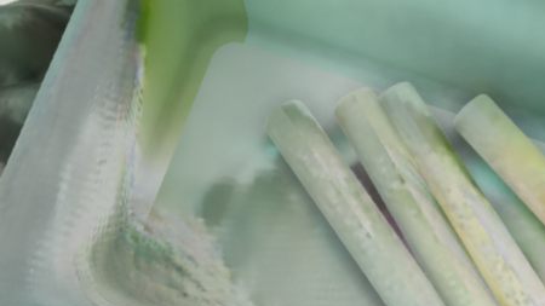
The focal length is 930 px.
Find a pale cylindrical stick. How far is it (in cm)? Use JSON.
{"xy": [313, 156], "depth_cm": 45.3}
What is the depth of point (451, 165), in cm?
45.4
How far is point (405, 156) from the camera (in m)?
0.455
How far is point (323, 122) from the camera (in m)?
0.482
